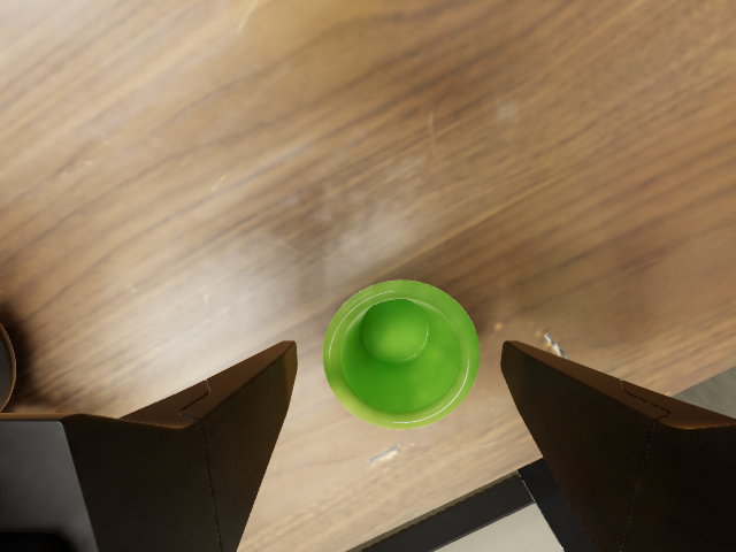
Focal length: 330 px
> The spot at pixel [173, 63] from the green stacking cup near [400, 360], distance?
142 millimeters.
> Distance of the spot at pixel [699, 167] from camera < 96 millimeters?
Nope.
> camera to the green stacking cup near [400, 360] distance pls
136 millimeters.
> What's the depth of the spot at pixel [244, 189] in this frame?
128 millimeters.
